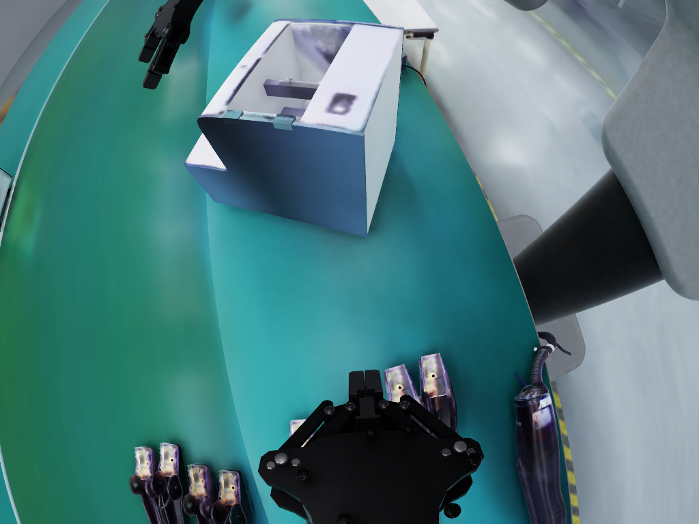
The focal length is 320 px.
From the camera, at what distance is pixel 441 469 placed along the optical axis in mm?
102

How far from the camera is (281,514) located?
0.232 m

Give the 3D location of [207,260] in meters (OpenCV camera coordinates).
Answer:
(-0.151, -0.001, 0.322)

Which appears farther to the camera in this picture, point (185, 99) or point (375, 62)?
point (185, 99)

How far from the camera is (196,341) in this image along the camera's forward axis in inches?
11.59

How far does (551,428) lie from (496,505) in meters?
0.095

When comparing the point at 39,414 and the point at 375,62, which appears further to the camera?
the point at 39,414

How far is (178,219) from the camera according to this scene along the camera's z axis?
0.341m

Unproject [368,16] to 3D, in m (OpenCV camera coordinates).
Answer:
(0.034, -0.429, 0.449)

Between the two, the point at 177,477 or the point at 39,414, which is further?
the point at 39,414

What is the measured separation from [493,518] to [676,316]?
153.4 cm

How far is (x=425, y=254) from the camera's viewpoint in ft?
1.000

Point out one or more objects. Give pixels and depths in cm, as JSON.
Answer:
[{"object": "dark purple clamp", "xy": [218, 512], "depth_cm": 21.4}, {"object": "screw feeder box", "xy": [345, 126], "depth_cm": 16.8}, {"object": "dark electric screwdriver", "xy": [537, 447], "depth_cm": 20.7}]

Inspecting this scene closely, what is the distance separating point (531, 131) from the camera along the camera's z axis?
4.101 ft

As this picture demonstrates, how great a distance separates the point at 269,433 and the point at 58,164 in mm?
601

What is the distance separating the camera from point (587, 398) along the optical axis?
0.877 metres

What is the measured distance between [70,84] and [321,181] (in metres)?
0.846

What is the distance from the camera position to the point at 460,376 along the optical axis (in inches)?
10.47
